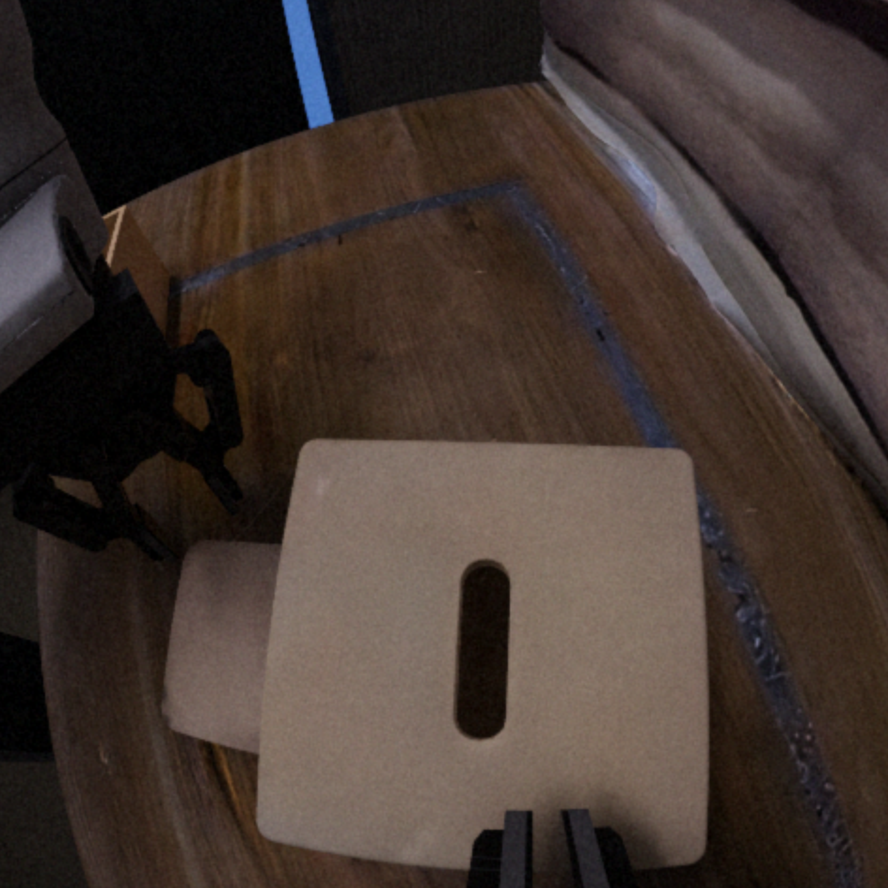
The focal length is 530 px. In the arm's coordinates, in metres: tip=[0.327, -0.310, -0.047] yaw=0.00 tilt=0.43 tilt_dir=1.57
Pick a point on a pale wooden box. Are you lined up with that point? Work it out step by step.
Pale wooden box: at (522, 625)
Spot straight below the gripper: (538, 819)
Offset right in the picture: about -0.005 m
Offset up in the picture: about 0.064 m
Picture right, in the arm's axes = (cos(yaw), sin(yaw)) = (cos(0.00), sin(0.00)) = (1.000, 0.000)
Picture up, in the arm's axes = (-sin(yaw), cos(yaw)) = (0.000, 1.000)
Move = offset right * picture right + offset up * picture up = -0.005 * (1.000, 0.000) + 0.064 * (0.000, 1.000) = (-0.005, 0.064) m
Goal = tip + move = (0.327, -0.310) + (-0.005, 0.064) = (0.322, -0.246) m
Distance to move = sqrt((-0.005)^2 + 0.064^2) = 0.064 m
Lined up (within 0.02 m)? 0.064 >= 0.02, so no
